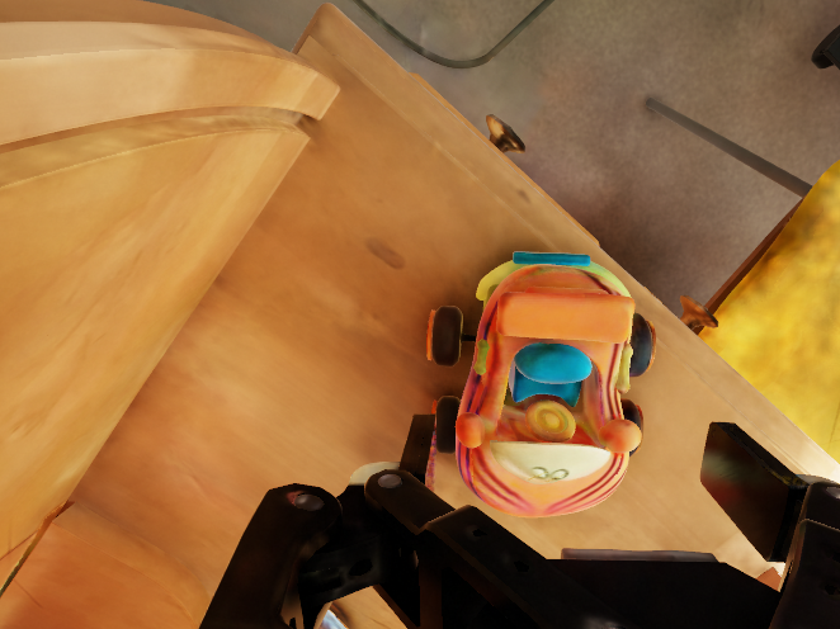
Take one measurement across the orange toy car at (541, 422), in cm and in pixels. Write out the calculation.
Actual size ≈ 11.5 cm
Edges: (541, 252), (541, 517)
Size in the image = 517 - 252 = 265 px
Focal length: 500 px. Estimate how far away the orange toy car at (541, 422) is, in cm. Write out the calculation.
Distance from the camera = focal length · actual size / size in the image = 500 · 11.5 / 265 = 21.7 cm
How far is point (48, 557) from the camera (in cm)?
27.4
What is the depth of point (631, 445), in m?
0.200
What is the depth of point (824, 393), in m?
0.486
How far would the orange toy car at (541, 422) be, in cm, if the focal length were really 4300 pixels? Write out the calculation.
Distance from the camera = focal length · actual size / size in the image = 4300 · 11.5 / 265 = 186.6 cm
